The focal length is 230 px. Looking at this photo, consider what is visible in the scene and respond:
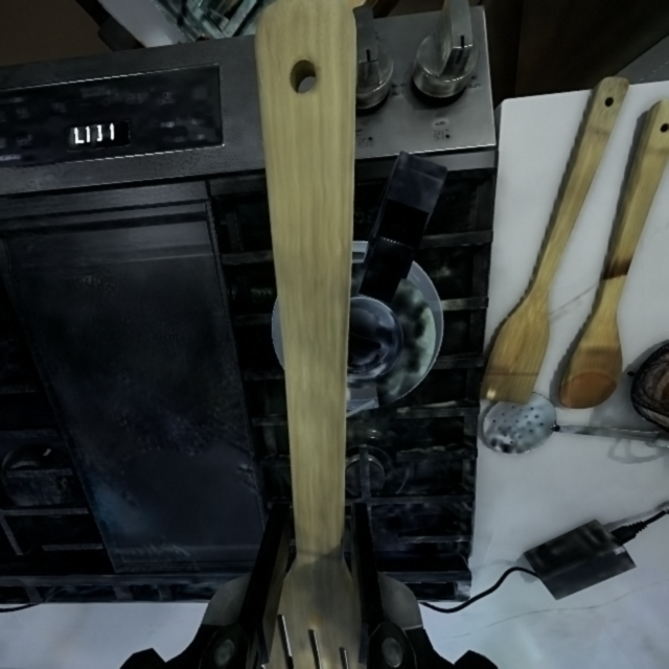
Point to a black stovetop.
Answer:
(467,408)

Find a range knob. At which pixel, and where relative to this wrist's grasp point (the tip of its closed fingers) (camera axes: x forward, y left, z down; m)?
[447, 42], offset (0.071, -0.093, -0.309)

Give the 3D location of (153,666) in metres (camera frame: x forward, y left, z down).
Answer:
(0.057, 0.045, 0.083)

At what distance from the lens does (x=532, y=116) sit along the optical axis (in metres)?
0.21

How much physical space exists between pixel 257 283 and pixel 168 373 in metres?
0.14

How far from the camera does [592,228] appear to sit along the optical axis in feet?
0.76

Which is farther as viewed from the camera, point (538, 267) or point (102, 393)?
point (102, 393)

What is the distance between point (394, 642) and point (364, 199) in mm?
279

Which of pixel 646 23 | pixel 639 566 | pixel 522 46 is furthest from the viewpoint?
pixel 522 46

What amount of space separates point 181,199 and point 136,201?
43 mm

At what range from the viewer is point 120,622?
1.305 feet

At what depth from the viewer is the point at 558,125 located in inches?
8.40

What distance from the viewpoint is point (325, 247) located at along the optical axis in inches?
2.72

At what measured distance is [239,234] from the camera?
237 millimetres

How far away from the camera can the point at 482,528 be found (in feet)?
1.07

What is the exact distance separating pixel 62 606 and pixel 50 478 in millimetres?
269

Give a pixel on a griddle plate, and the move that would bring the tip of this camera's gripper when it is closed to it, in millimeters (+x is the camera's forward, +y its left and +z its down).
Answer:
(155, 295), offset (132, 179, -125)

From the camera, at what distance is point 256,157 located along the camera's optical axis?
0.718 ft

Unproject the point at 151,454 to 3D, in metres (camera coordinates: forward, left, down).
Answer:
(0.282, 0.225, 0.147)

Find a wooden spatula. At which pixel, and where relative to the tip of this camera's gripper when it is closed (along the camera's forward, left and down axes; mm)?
(316, 401), offset (-24, 0, -61)

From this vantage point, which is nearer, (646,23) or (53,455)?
(53,455)
